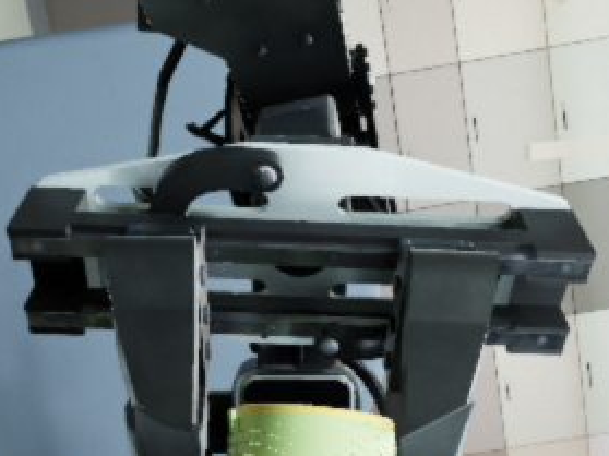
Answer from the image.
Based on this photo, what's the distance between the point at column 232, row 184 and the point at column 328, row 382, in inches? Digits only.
3.9
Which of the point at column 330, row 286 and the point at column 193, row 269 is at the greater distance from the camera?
point at column 330, row 286
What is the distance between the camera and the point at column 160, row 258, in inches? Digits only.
6.3
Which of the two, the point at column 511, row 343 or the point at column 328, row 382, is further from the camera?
point at column 328, row 382
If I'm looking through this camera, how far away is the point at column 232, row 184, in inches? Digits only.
7.7
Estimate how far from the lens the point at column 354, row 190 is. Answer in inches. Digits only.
8.2
